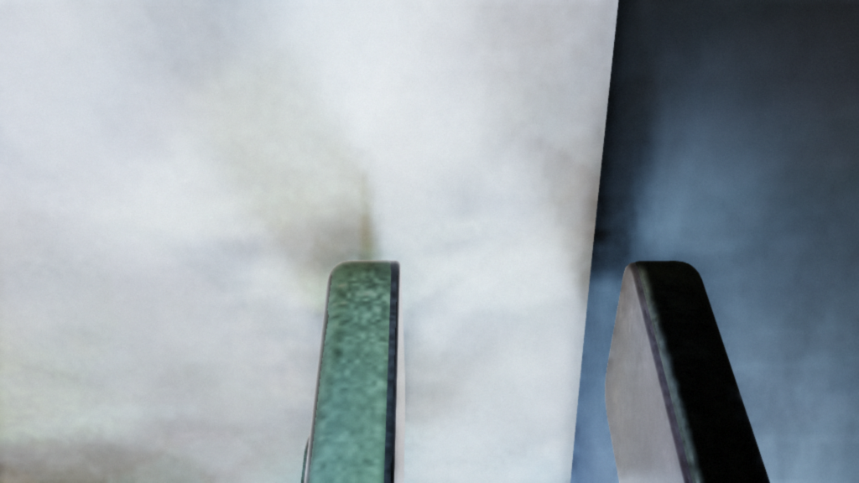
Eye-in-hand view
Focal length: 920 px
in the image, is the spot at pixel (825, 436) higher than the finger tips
No.
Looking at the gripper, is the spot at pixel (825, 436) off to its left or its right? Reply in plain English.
Pretty sure it's right.
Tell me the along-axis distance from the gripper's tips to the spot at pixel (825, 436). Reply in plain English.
About 7 mm, forward only.
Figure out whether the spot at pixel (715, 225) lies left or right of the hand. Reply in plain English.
Confirmed: right.
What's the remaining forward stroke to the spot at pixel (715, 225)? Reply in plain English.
Around 7 mm forward.
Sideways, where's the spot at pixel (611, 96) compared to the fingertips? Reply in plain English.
It's 9 mm to the right.
